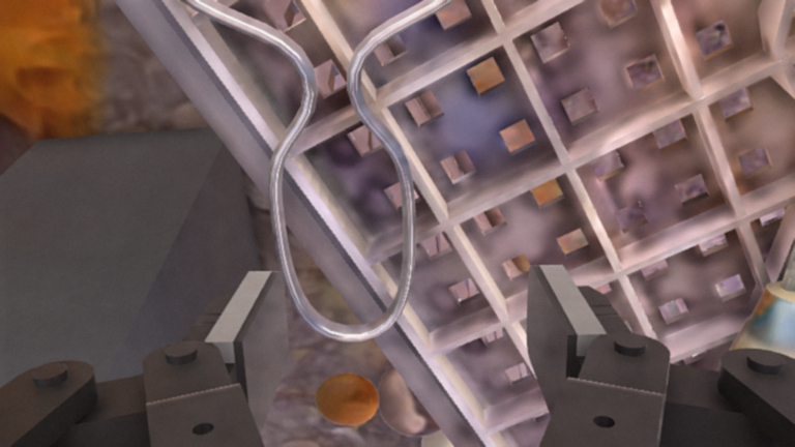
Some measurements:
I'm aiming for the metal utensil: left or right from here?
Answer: left
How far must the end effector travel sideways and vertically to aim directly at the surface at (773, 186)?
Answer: 11.1 cm right / 1.3 cm up
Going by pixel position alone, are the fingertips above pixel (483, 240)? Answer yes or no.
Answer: no
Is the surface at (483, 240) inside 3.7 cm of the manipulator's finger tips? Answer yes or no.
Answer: no
